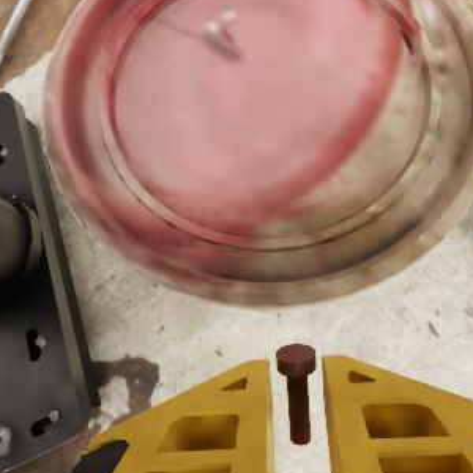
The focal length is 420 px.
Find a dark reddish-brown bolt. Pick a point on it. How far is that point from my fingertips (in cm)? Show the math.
Where the fingertips would meet: at (296, 372), depth ≈ 8.9 cm
Dark reddish-brown bolt: at (295, 372), depth ≈ 8.2 cm
Ahead = object depth − fingertip depth = 8.2 − 8.9 = -0.7 cm
Right of the fingertips ≈ -0.1 cm
Down from the fingertips ≈ -0.3 cm
Total distance = √(ahead² + right² + down²) = √((-0.7)² + (-0.1)² + (-0.3)²) = 0.8 cm
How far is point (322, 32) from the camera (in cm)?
15.5
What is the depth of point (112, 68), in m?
0.151
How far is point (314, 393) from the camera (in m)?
0.204
